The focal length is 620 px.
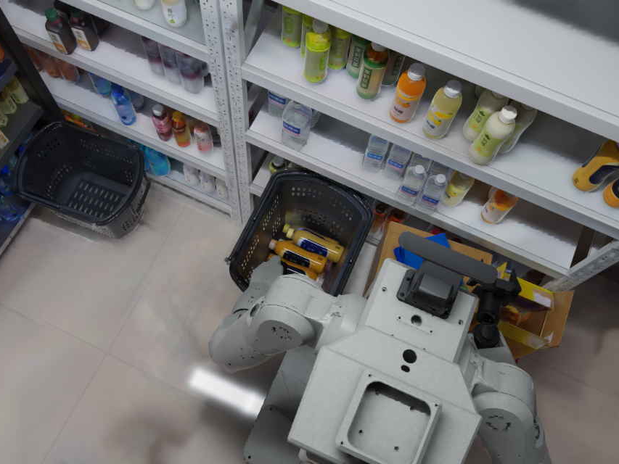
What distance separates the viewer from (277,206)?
7.344ft

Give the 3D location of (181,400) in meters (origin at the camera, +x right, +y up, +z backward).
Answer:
(-0.535, -0.706, -2.584)

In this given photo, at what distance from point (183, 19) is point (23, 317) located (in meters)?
1.623

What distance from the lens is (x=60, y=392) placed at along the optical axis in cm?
256.5

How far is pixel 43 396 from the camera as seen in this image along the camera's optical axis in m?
2.555

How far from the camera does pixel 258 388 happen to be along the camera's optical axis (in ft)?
8.598

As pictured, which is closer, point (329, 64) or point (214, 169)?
point (329, 64)

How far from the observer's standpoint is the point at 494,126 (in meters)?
1.467

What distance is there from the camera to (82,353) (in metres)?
2.627

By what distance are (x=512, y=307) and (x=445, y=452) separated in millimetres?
1341

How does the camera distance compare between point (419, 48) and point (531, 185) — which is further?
point (531, 185)

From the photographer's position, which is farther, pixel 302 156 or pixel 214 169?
pixel 214 169

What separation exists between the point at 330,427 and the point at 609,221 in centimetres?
101.2

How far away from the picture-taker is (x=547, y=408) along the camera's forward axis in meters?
2.667

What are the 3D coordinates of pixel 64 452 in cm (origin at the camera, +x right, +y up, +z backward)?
(-98.9, -89.1, -248.6)

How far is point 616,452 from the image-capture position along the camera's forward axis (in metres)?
2.621

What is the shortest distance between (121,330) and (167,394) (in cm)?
34.5

